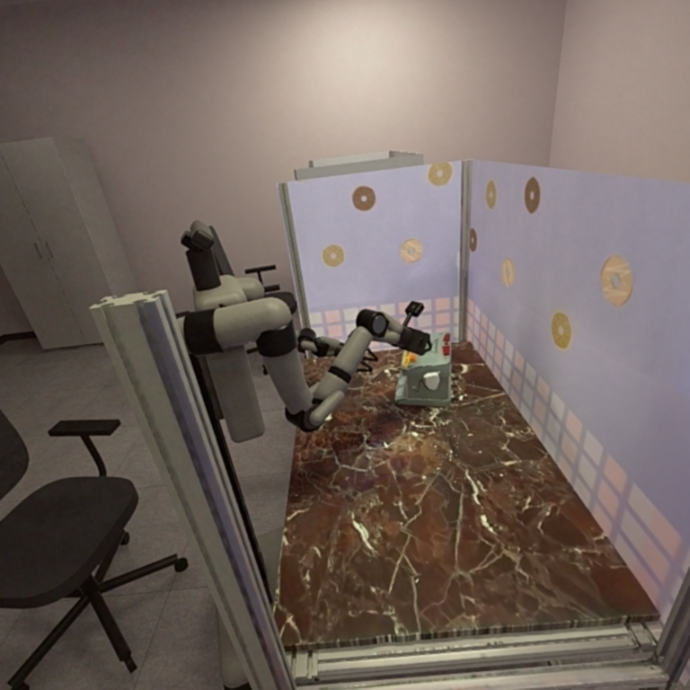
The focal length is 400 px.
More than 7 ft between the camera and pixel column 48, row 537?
no
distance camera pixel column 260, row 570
4.4 ft
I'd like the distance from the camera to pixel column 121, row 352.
1.3 ft
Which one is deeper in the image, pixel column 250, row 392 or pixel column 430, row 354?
pixel column 430, row 354
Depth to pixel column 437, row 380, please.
4.1 ft
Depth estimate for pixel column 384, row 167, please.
7.3 ft
